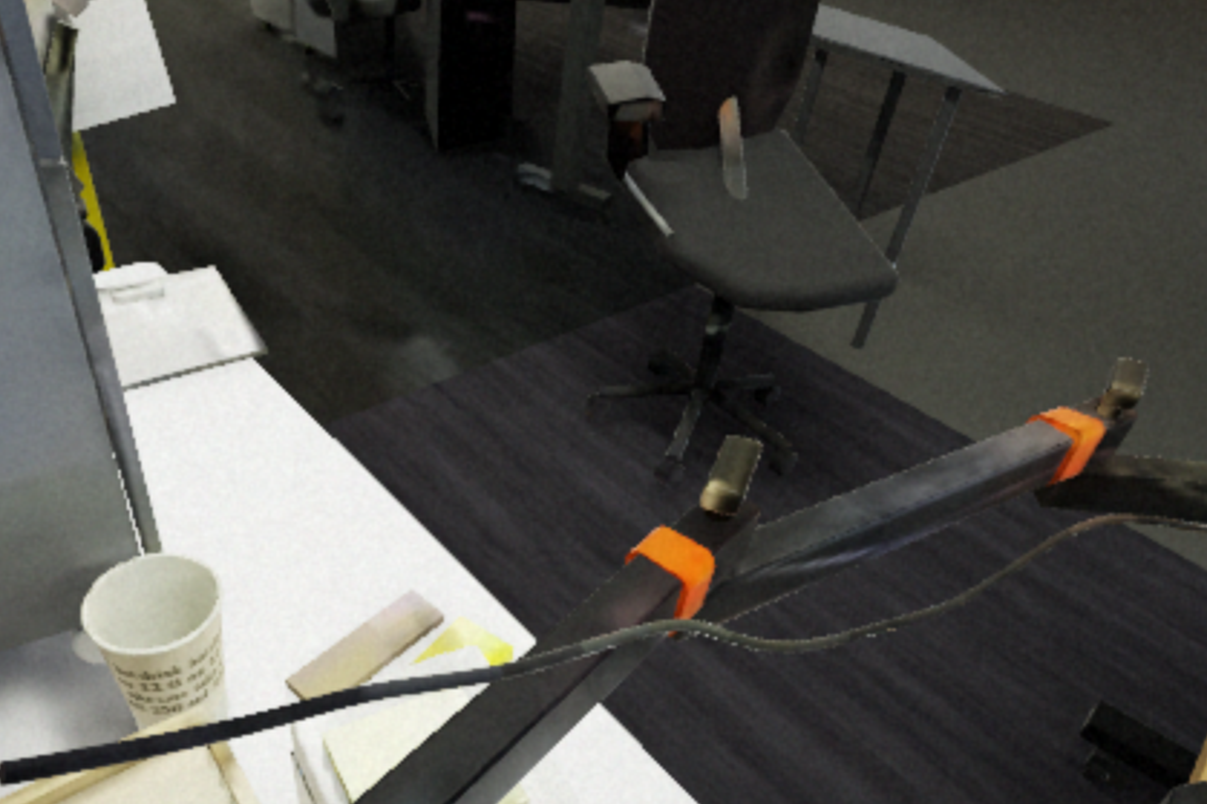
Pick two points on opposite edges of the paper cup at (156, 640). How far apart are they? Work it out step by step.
Actual span ~ 7.0 cm
Endpoints: (101, 648), (221, 632)
Span in pixels = sqrt((221 - 101)**2 + (648 - 632)**2) = 121 px
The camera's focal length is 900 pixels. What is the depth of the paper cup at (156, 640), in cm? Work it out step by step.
Distance from the camera = focal length * actual span / span in pixels = 900 * 7.0 / 121 = 52.1 cm
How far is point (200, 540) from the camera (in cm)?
76.6
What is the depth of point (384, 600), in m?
0.727
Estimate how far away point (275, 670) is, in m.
0.669
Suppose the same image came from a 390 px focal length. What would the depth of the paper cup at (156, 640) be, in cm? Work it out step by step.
Distance from the camera = focal length * actual span / span in pixels = 390 * 7.0 / 121 = 22.6 cm
